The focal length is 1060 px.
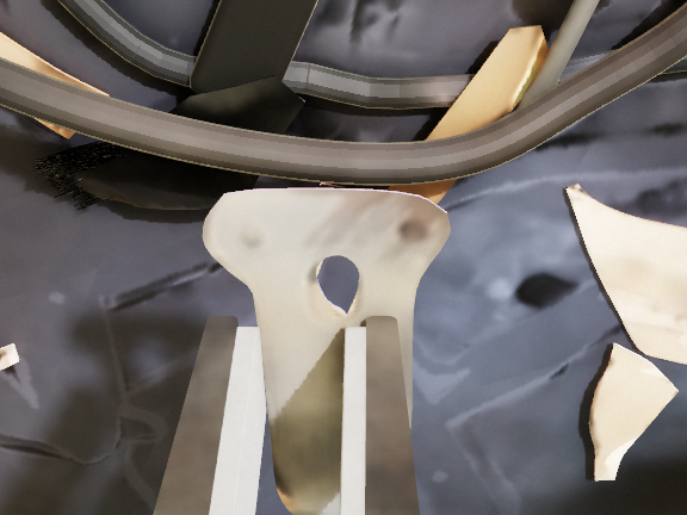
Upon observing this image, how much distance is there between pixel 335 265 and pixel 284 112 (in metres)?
0.045

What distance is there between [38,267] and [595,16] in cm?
13.5

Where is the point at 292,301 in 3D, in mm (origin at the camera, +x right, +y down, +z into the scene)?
(-7, 6, 149)

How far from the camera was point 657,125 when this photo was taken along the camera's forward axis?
0.223 m

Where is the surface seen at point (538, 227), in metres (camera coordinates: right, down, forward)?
(0.044, -0.007, 0.236)

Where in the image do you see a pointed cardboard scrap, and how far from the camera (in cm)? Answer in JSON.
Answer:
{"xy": [643, 384], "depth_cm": 25.3}

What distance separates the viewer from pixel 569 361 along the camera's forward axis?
0.254 m

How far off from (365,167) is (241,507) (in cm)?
8.4

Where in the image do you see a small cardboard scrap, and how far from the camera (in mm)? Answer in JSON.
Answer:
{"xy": [11, 355], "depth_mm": 255}

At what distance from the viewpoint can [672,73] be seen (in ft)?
0.714

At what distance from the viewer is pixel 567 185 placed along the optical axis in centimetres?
23.1

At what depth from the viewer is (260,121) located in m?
0.211

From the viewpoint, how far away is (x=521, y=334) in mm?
251

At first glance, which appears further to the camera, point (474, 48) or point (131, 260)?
point (131, 260)

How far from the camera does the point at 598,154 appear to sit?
0.745ft

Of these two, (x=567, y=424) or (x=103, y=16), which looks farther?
(x=567, y=424)

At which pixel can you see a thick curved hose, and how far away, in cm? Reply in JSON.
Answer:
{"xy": [526, 130], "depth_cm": 19.7}

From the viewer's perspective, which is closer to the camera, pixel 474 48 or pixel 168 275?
pixel 474 48

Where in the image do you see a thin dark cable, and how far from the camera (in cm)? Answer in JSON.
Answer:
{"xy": [303, 78], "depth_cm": 21.4}

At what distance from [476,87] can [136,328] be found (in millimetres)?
100

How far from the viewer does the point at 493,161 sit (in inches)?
7.81

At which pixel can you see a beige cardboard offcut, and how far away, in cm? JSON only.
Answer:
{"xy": [653, 264], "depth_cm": 23.8}
